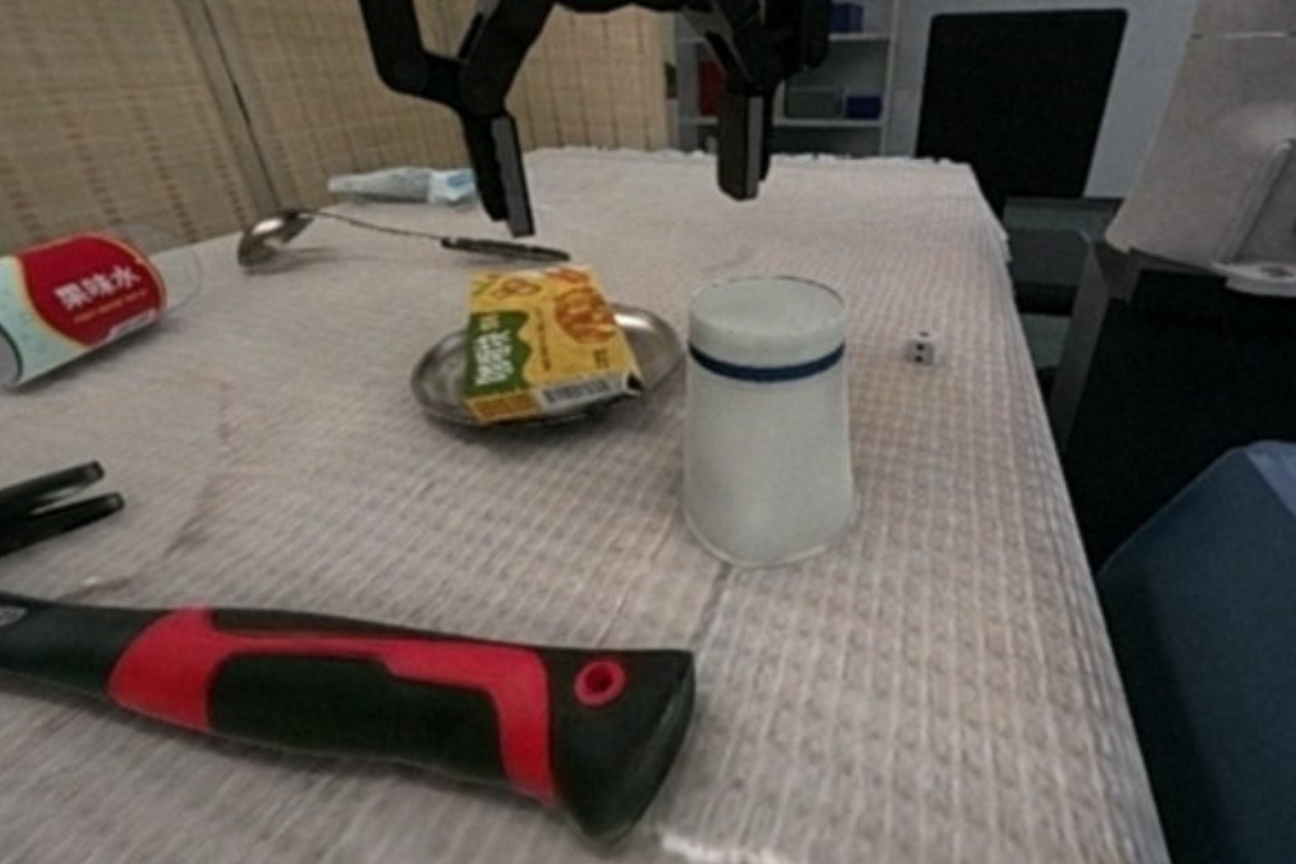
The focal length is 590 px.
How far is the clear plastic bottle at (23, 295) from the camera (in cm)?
32.5
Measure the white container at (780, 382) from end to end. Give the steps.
True size ≈ 10.4 cm
Endpoints: (749, 275), (773, 566)
Size in the image = sqrt((773 - 749)^2 + (566 - 275)^2) = 292 px
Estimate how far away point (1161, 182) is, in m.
0.41
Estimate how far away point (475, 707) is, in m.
0.14
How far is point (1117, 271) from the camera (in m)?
0.45
